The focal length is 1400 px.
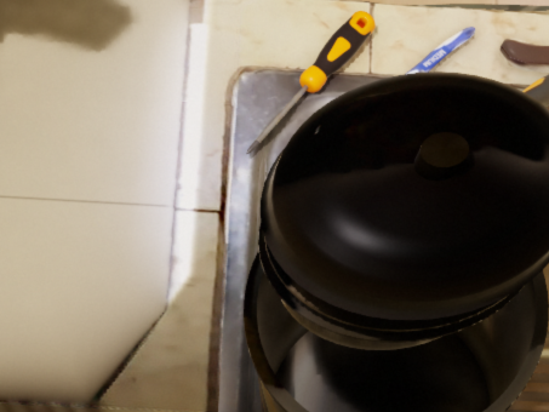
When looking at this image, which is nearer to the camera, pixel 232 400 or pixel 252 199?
pixel 232 400

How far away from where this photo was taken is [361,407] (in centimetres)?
123.9

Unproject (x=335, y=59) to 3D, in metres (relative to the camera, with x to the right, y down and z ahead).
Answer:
(0.060, -0.145, 1.384)

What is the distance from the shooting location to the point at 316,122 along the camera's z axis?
3.195 feet

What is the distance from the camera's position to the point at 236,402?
1.230m

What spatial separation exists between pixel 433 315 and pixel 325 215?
0.102 metres

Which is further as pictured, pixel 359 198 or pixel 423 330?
pixel 423 330

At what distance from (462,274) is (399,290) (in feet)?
0.143

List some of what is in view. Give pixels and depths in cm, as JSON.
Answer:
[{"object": "brown handled knife", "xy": [521, 52], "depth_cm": 141.4}, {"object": "black pot", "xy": [396, 182], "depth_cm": 93.7}, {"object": "orange black screwdriver", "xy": [365, 26], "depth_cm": 140.6}]

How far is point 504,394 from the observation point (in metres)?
1.050

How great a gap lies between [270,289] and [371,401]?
0.177 metres

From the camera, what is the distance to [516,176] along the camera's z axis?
3.107ft

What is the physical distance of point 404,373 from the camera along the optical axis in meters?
1.257

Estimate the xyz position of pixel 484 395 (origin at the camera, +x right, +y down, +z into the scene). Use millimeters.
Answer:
(189, 171, 1251)

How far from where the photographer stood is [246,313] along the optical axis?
1.071 metres

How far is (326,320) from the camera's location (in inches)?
39.18

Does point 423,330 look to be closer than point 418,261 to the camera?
No

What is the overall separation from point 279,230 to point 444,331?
147 mm
